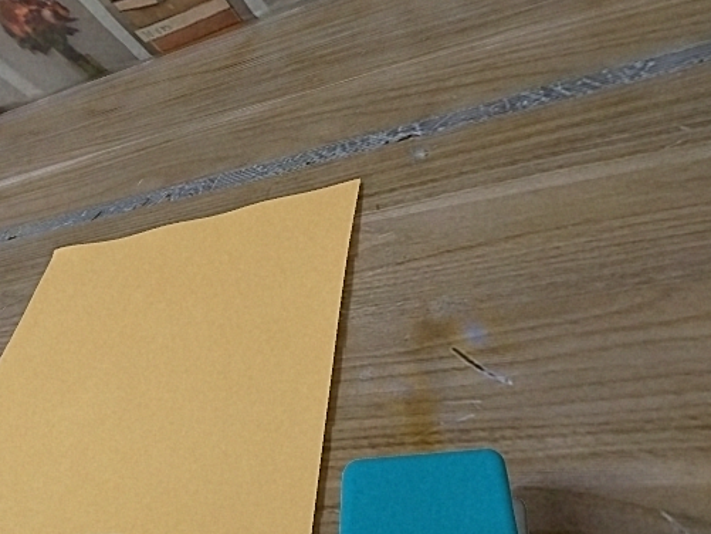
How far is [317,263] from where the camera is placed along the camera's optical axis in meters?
0.344

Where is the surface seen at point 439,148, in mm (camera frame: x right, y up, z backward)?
(63, 81, -365)

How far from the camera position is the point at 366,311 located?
0.304 m

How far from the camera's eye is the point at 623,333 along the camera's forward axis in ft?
0.745

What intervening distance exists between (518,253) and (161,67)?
55.1 cm

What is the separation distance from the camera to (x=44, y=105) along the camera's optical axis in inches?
29.93

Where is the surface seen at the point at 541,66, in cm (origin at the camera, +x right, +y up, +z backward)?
(13.8, 14.2, -37.1)

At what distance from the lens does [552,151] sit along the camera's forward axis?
0.317 m

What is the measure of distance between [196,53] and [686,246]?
586mm

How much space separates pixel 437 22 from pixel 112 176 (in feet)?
1.132

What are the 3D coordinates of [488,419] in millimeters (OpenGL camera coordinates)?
(65, -73, -231)

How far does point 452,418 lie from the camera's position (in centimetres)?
24.0

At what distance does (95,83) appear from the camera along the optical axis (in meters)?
0.732

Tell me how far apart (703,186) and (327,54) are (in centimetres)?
36.8

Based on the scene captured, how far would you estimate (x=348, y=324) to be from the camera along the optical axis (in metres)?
0.304

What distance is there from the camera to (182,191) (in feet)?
1.567

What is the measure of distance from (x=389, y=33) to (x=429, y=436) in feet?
1.269
